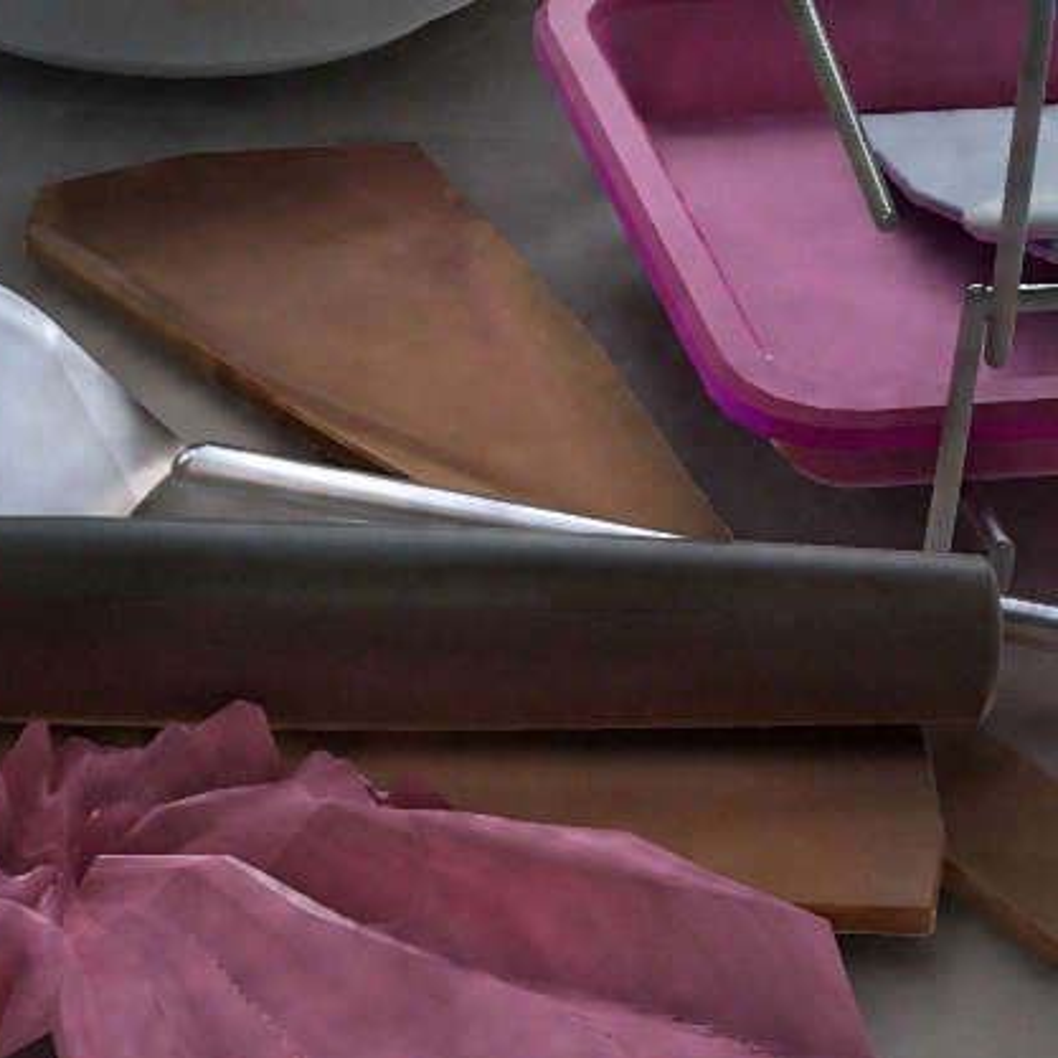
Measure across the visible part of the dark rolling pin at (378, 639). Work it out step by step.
Physical span: about 3.0 cm
Opposite edges: (377, 728), (381, 523)
Span in pixels = sqrt((381 - 377)^2 + (728 - 523)^2) = 205 px
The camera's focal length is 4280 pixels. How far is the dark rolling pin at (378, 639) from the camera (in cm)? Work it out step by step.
Distance = focal length * physical span / span in pixels = 4280 * 3.0 / 205 = 62.6 cm
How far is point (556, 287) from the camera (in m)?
0.762
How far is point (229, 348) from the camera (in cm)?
72.8
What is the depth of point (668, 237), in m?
0.690
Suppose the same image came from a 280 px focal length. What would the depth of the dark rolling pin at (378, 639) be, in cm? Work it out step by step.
Distance = focal length * physical span / span in pixels = 280 * 3.0 / 205 = 4.1 cm
